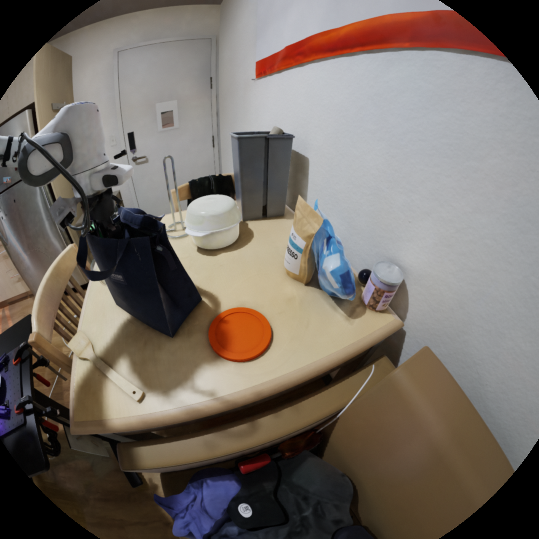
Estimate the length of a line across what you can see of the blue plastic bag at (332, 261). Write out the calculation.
Physical size ~ 21.2 cm
Edge pixels: (322, 212), (340, 298)
Size in pixels = sqrt((340 - 322)**2 + (298 - 212)**2) = 88 px
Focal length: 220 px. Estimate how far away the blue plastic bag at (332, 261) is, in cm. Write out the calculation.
Distance = focal length * physical size / size in pixels = 220 * 21.2 / 88 = 53.0 cm
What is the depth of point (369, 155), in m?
0.51
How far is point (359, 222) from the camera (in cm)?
63.9
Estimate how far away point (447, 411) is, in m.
0.26
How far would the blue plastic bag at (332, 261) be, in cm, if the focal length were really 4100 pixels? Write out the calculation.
Distance = focal length * physical size / size in pixels = 4100 * 21.2 / 88 = 987.7 cm
